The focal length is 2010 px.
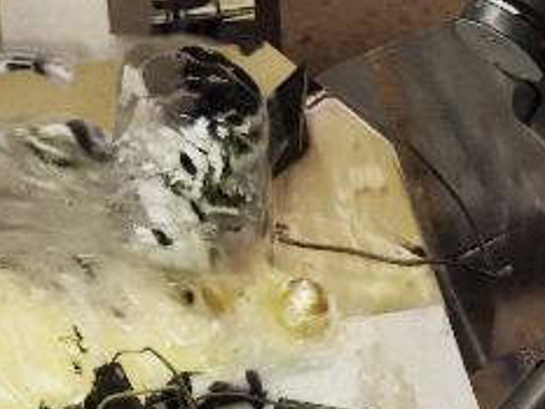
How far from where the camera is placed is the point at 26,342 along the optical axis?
2081 mm

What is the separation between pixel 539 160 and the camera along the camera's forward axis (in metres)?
2.691

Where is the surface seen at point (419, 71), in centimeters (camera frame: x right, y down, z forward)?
(21.0, -19.0, 286.8)

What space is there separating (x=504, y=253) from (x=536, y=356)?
730 millimetres

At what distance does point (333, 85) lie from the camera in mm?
2848

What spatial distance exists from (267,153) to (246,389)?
0.379 meters

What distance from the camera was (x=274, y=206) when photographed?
232.9 cm

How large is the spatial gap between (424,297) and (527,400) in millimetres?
502

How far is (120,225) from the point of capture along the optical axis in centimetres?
219.9

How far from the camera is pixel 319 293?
2.124 m

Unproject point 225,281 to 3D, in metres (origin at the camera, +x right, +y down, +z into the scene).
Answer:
(-0.050, 0.082, 2.146)

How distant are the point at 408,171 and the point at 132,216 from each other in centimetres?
58.5

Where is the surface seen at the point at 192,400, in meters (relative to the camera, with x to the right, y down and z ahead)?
(-0.081, 0.201, 2.058)

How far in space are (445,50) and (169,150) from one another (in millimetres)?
725

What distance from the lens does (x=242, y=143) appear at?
7.645 feet

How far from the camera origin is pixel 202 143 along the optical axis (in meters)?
2.314

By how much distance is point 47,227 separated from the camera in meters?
2.218
